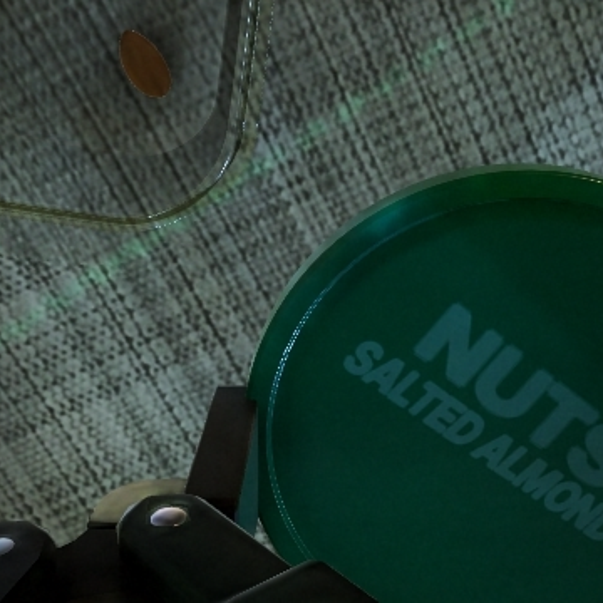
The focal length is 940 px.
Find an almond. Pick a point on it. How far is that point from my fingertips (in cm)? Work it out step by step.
Where the fingertips would meet: at (492, 408), depth ≈ 17.1 cm
Almond: at (138, 62), depth ≈ 20.9 cm
Ahead = object depth - fingertip depth = 20.9 - 17.1 = 3.8 cm
Right of the fingertips ≈ -7.3 cm
Down from the fingertips ≈ -7.2 cm
Distance = √(ahead² + right² + down²) = √(3.8² + (-7.3)² + (-7.2)²) = 10.9 cm
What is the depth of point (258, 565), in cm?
10.2
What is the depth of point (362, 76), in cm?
22.0
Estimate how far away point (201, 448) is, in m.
0.133
